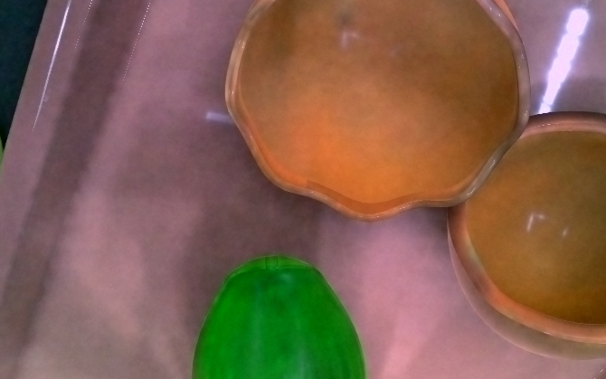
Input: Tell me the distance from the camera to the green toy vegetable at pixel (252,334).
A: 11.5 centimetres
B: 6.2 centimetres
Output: A
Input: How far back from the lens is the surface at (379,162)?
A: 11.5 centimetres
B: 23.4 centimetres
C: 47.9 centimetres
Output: A
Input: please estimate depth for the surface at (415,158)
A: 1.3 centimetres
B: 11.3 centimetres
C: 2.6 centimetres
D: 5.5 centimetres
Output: B
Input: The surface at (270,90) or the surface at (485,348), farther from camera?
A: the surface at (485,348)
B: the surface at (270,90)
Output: A
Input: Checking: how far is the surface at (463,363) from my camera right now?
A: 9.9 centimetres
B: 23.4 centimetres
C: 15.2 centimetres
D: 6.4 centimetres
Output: C
